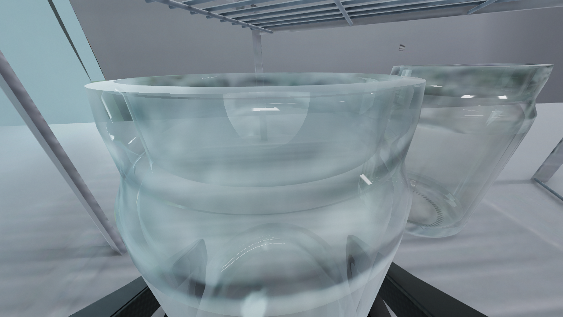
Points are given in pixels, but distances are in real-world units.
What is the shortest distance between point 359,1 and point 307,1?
0.036 metres

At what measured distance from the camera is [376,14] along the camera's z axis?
6.18 inches

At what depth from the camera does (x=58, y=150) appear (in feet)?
0.287

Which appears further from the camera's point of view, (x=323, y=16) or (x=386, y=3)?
(x=323, y=16)

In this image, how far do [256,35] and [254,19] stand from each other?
71mm

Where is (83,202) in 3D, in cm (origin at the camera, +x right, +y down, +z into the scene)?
(-11.7, 2.6, 10.4)

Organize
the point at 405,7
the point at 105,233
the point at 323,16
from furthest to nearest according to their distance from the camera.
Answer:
the point at 323,16 → the point at 405,7 → the point at 105,233

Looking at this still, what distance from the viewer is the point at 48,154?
9.1 centimetres

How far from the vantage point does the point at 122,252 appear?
0.396 ft

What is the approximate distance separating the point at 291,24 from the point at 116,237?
239mm

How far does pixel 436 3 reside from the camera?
129mm

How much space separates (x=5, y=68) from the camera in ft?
0.234

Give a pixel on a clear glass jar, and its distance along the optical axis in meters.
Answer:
(226, 192), 0.020 meters

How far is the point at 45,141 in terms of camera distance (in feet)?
0.274

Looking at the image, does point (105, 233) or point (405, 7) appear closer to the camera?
point (105, 233)

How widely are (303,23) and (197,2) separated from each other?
11.1cm

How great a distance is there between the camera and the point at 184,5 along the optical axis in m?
0.114

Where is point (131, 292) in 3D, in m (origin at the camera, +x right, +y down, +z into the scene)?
(-0.044, 0.040, 0.052)
